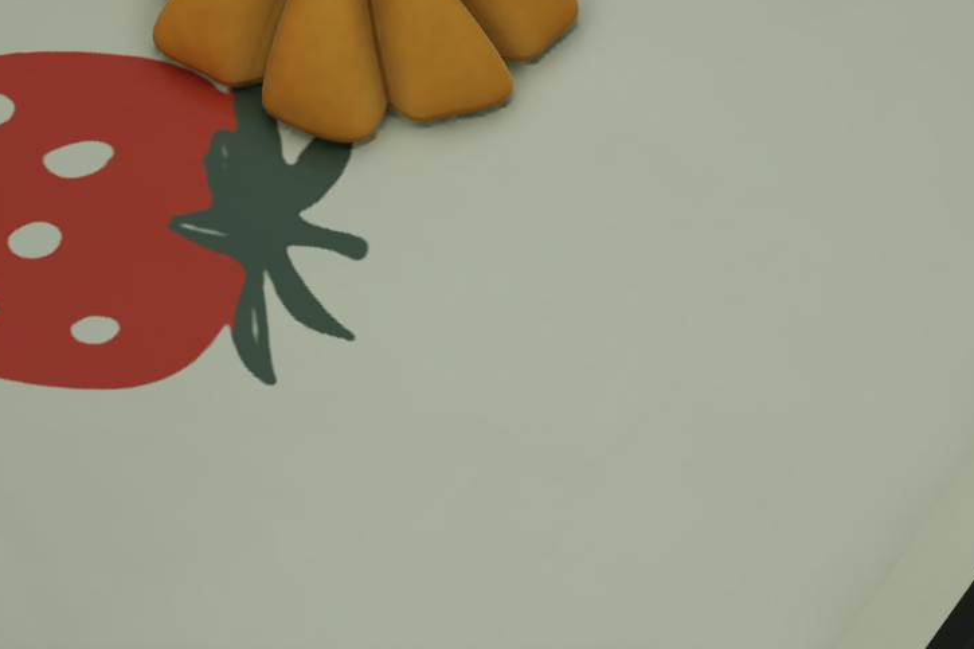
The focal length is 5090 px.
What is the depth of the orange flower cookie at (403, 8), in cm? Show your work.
Actual size ≈ 4.6 cm
Endpoints: (162, 8), (578, 8)
Size in the image = 578 − 162 = 416 px
Distance from the camera = focal length × actual size ÷ size in the image = 5090 × 4.6 ÷ 416 = 56.3 cm
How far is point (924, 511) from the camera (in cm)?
51.8
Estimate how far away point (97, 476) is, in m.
0.518
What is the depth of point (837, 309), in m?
0.538
